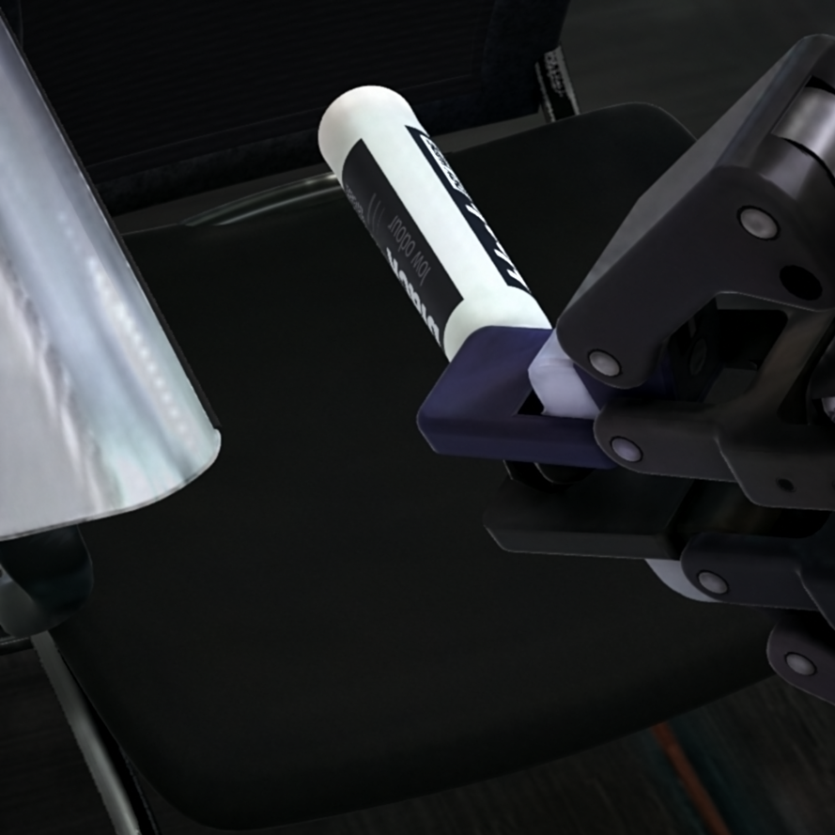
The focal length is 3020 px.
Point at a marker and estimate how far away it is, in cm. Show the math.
Pixel: (413, 171)
Opposite edges: (382, 251), (469, 197)
Size in pixels = √((469 − 382)² + (251 − 197)²) = 102 px
True size ≈ 1.8 cm
Depth = focal length × true size / size in pixels = 3020 × 1.8 / 102 = 53.3 cm
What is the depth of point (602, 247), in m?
1.674
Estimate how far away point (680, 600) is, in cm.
148.6
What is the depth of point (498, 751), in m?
1.419
